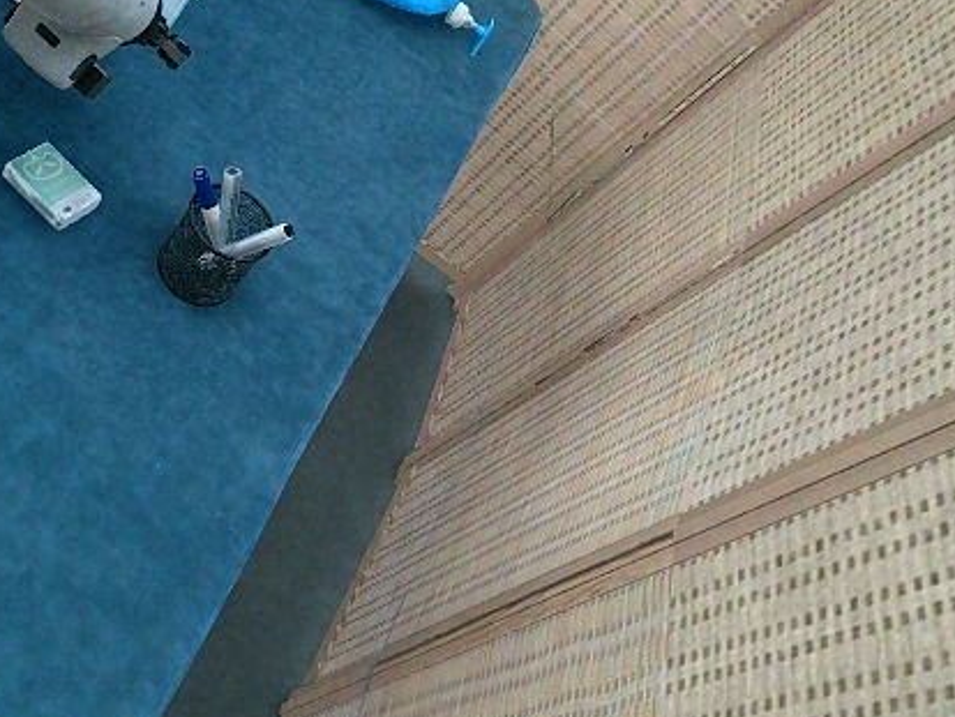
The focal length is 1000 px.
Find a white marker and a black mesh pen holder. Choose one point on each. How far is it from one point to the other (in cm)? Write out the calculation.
White marker: at (275, 236), depth: about 95.3 cm
Black mesh pen holder: at (188, 287), depth: about 99.0 cm
Difference across the image: about 10.4 cm
Depth difference = 99.0 - 95.3 = 3.7 cm
Total distance = sqrt(difference across the image^2 + depth difference^2) = sqrt(10.4^2 + 3.7^2) = 11.0 cm
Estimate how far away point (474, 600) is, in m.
1.316
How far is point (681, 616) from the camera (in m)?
0.962
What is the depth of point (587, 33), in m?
1.755
